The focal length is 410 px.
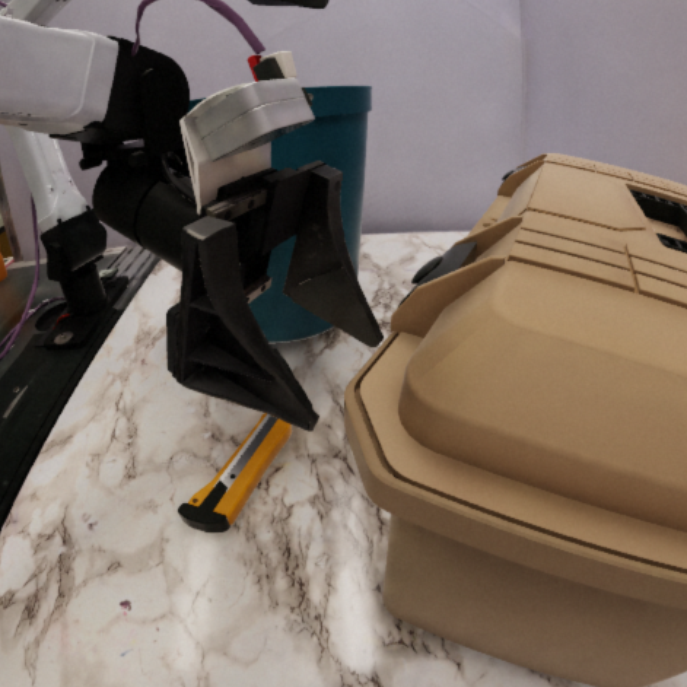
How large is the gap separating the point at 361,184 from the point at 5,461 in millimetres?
474

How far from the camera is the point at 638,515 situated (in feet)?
0.292

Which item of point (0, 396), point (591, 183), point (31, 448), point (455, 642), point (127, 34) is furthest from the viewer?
point (127, 34)

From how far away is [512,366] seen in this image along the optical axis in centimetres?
10.2

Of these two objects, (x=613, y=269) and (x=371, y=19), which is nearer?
(x=613, y=269)

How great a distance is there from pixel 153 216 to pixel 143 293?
41.9 cm

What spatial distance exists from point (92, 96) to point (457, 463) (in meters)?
0.236

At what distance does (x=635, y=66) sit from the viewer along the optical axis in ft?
1.209

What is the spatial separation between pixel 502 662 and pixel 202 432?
308 millimetres

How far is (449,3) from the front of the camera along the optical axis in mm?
578

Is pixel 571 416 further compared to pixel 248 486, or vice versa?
pixel 248 486

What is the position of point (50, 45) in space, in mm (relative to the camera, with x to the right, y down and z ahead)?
(-143, -149, 128)

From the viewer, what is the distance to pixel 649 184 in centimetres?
27.4

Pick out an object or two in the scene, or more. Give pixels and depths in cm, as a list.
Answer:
- yellow utility knife [239, 471]: 30.2 cm
- tan toolbox [590, 368]: 9.3 cm

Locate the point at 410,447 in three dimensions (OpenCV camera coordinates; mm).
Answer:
(20, 31, 119)

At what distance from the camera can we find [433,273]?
0.166 meters

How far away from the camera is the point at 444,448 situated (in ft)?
0.376

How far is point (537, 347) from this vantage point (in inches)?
3.89
